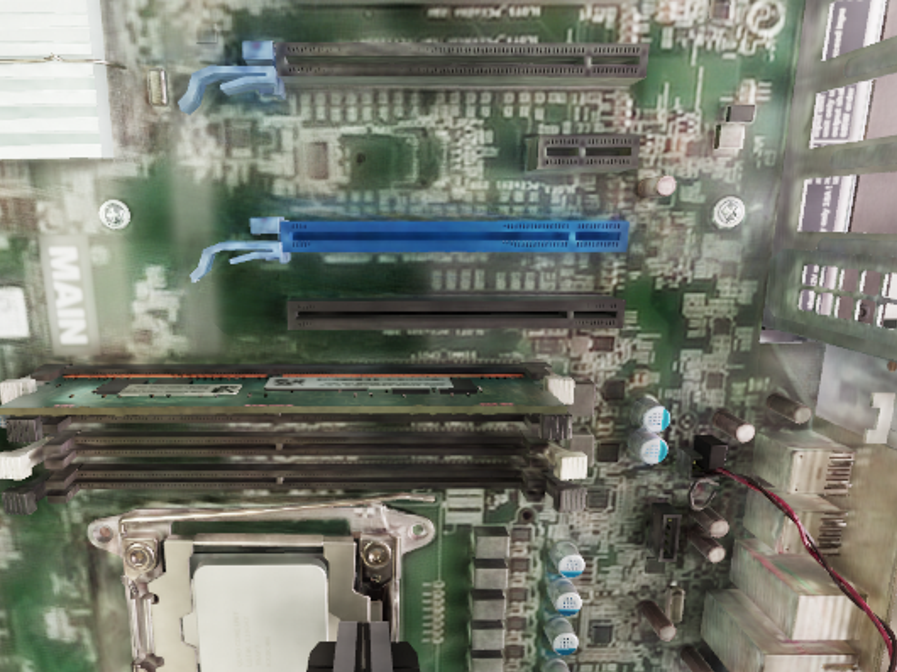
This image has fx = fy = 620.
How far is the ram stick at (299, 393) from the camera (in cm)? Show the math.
Physical size ≈ 13.3 cm
Edges: (20, 395), (553, 393)
Size in the image = √((553 - 20)² + (395 - 393)²) = 533 px
Depth = focal length · physical size / size in the image = 620 · 13.3 / 533 = 15.5 cm
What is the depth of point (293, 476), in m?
0.178
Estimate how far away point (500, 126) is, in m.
0.162
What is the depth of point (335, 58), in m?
0.150
